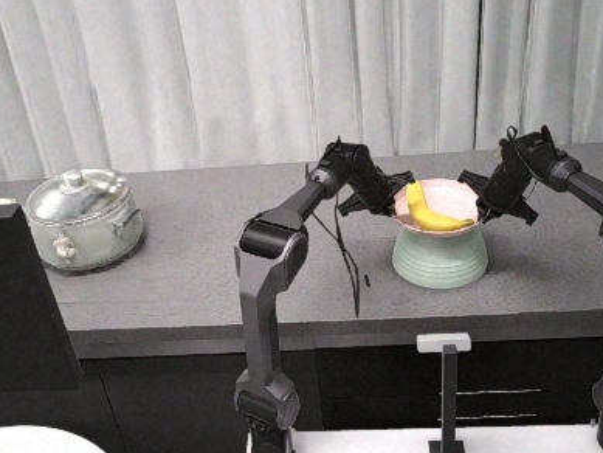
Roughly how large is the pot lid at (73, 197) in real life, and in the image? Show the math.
True span ≈ 23.2 cm
Opposite edges: (26, 213), (128, 179)
Span in the image = √((128 − 26)² + (213 − 179)²) = 108 px
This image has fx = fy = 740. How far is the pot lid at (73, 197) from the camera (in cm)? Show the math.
Distance from the camera = focal length × true span / span in the image = 740 × 23.2 / 108 = 159.0 cm
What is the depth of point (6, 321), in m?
1.055
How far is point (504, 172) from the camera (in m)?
1.246
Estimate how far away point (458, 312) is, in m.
1.388
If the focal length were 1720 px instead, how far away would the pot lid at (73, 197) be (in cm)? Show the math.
Distance from the camera = focal length × true span / span in the image = 1720 × 23.2 / 108 = 369.5 cm
